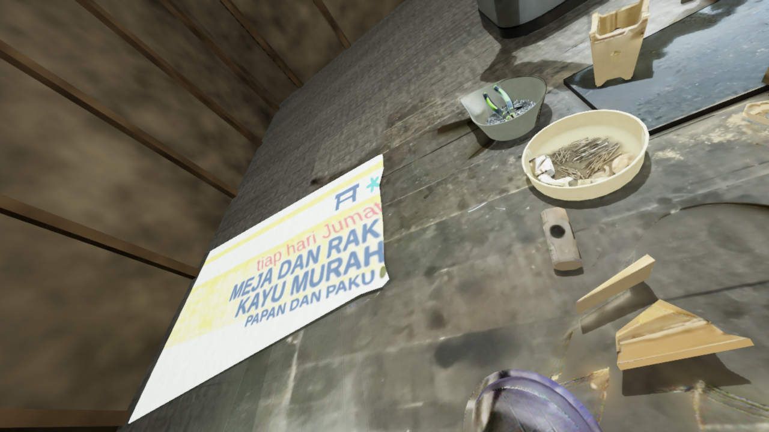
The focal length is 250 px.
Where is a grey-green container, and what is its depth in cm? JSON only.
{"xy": [530, 91], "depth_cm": 84.4}
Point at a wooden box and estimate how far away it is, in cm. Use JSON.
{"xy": [621, 57], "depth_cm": 66.1}
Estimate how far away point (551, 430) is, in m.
0.33
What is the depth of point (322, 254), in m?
1.07
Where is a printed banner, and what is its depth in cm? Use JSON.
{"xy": [299, 288], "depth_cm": 102.9}
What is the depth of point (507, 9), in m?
1.00
